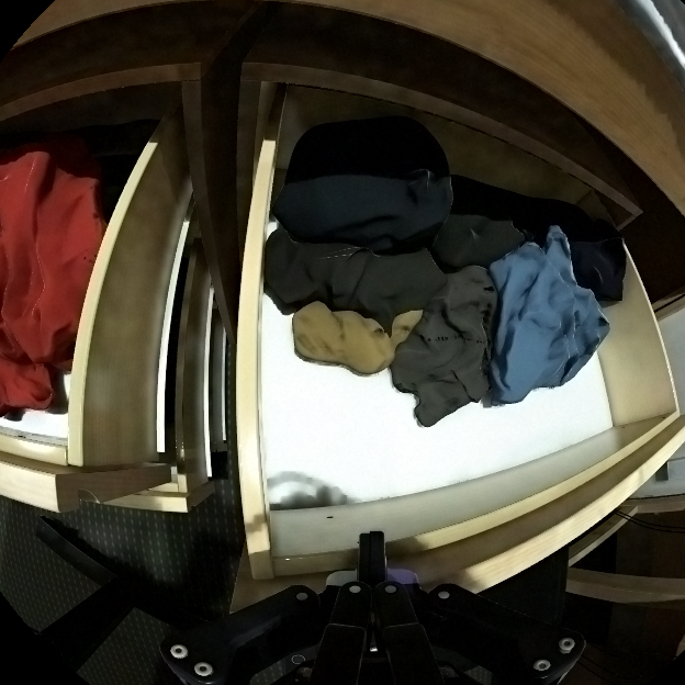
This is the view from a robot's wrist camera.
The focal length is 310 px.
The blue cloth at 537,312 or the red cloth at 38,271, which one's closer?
red cloth
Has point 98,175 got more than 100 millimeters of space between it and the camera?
yep
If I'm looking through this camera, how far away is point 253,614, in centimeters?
7.2
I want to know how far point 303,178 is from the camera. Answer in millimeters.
290
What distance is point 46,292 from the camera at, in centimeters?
18.7
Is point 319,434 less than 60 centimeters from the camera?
yep
